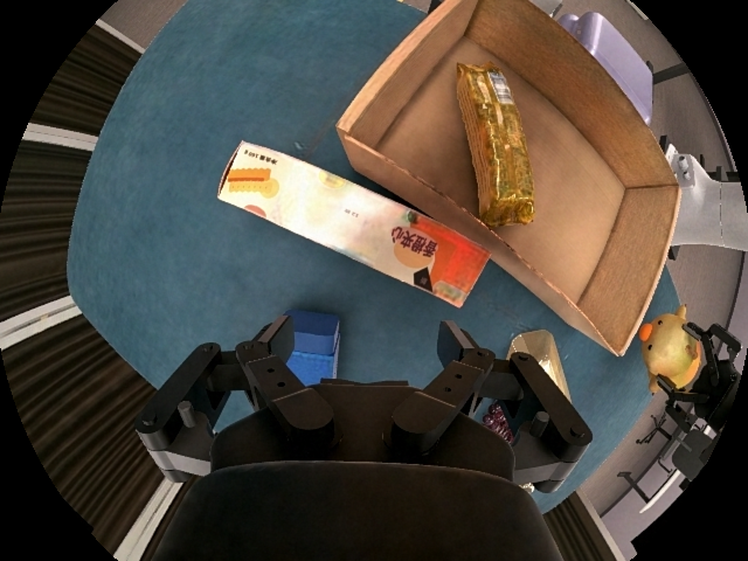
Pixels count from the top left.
Q: hmm, the golden snack packet... left of my hand or right?
Options: left | right
A: right
Q: hmm, the yellow animal toy at 656,351... left of my hand or right?
Options: left | right
A: right
Q: hmm, the spot at 449,288... left of my hand or right?
Options: left | right
A: right
Q: hmm, the spot at 240,160... left of my hand or right?
Options: right | left
A: left
Q: hmm, the spot at 387,226... left of my hand or right?
Options: right | left
A: right
Q: find the forward offset of the spot at 449,288 from the fingertips along the tool axis
Options: 9.7 centimeters | 2.5 centimeters | 5.0 centimeters
A: 5.0 centimeters
Q: Tell me the along-axis distance from the gripper's tips to the spot at 387,226.
Options: 5.1 centimeters | 3.0 centimeters
A: 5.1 centimeters
